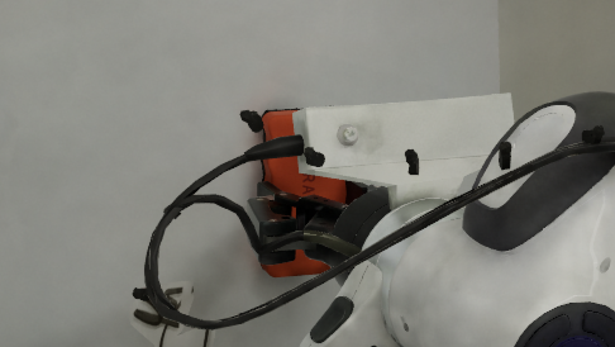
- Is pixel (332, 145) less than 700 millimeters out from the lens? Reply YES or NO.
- NO
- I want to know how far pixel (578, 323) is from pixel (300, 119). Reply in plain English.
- Roughly 216 millimeters in a straight line.
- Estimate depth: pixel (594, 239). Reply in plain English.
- 1011 millimeters from the camera.
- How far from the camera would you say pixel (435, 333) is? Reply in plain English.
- Roughly 1045 millimeters.
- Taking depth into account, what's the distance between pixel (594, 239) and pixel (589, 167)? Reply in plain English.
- Estimated: 38 millimeters.
